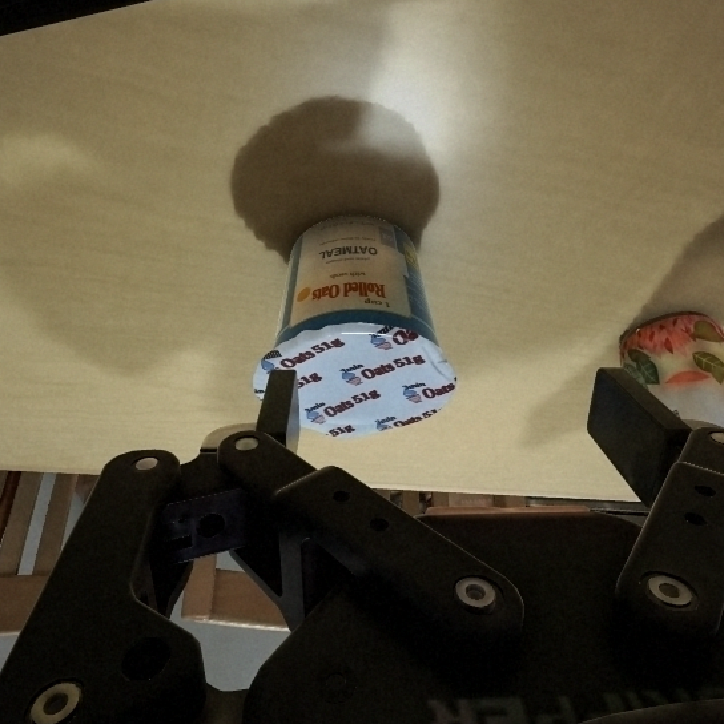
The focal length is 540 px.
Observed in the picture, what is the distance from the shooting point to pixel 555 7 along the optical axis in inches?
7.92

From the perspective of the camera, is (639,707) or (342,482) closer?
(639,707)

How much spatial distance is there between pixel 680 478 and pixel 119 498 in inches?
3.83

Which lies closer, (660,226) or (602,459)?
(660,226)

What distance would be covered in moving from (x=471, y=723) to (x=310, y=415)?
0.228 meters

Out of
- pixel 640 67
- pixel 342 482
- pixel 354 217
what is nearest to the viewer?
pixel 342 482

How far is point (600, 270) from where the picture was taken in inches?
12.68

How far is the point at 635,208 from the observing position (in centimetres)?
28.3

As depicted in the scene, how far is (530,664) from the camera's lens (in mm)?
69

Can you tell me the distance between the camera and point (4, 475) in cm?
71.5

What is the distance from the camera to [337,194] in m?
0.269

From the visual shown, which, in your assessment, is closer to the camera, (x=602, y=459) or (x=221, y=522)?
(x=221, y=522)

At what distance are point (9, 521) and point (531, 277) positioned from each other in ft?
2.315

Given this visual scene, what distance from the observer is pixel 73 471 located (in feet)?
1.757

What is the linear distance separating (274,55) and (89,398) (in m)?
0.313

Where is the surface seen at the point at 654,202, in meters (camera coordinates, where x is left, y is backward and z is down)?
(-0.152, -0.281, -0.083)

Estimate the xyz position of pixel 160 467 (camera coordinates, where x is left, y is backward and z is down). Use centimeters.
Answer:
(3.8, -10.4, 2.0)

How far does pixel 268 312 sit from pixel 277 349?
110mm

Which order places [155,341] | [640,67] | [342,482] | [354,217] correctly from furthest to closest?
[155,341]
[354,217]
[640,67]
[342,482]

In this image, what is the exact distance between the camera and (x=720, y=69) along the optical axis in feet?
0.732

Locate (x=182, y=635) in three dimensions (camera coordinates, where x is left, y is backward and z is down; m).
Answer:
(0.023, -0.070, 0.035)

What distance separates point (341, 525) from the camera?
0.271ft
